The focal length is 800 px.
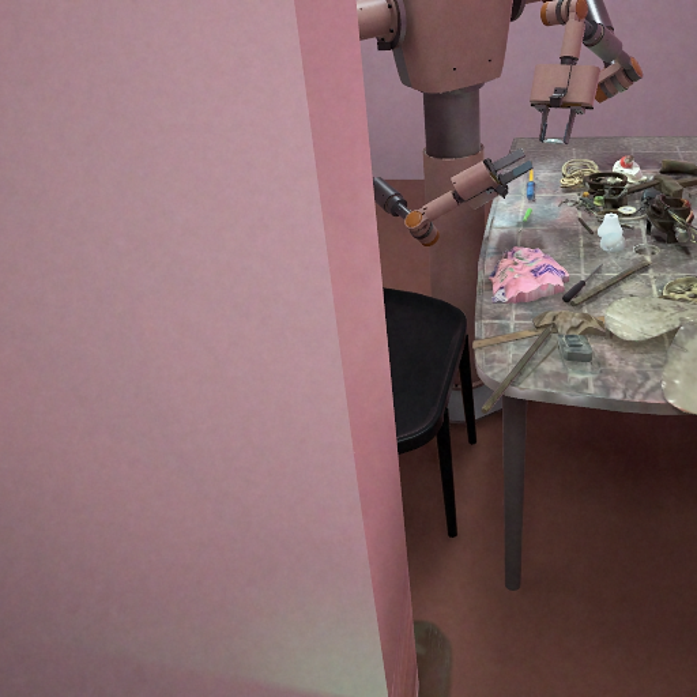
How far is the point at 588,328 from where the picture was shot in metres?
1.561

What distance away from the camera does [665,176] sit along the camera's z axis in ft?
6.877

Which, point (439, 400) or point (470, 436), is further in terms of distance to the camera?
point (470, 436)

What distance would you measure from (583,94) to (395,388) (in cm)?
83.3

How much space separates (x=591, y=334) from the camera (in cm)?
156.6

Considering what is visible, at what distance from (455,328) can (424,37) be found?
782mm

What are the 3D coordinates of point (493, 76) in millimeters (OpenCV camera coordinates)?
(390, -730, 2144)

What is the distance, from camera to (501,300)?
1706 mm

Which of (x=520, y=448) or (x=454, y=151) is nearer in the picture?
(x=520, y=448)

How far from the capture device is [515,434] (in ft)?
5.593

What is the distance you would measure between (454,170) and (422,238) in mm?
376

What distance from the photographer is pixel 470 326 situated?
8.325ft

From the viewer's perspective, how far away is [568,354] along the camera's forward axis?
149.7cm

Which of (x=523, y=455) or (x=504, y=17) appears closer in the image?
(x=523, y=455)

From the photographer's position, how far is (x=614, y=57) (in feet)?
6.443

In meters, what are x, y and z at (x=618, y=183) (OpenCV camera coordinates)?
(0.695, -0.425, 2.050)

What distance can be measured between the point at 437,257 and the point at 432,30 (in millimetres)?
681
